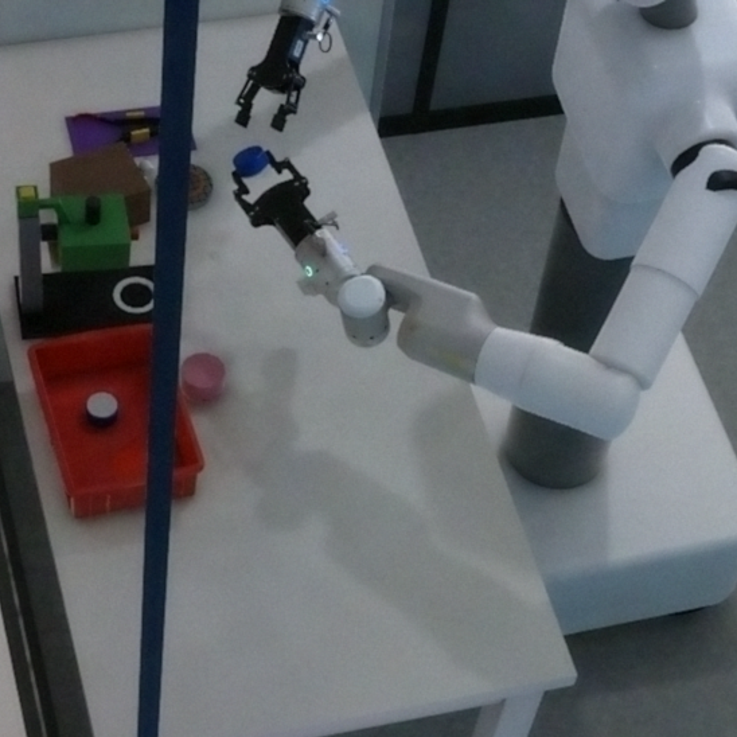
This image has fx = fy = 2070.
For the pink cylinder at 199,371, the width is 0.2 ft.
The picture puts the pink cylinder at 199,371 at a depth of 9.0 ft.
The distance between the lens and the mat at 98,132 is 9.8 ft.
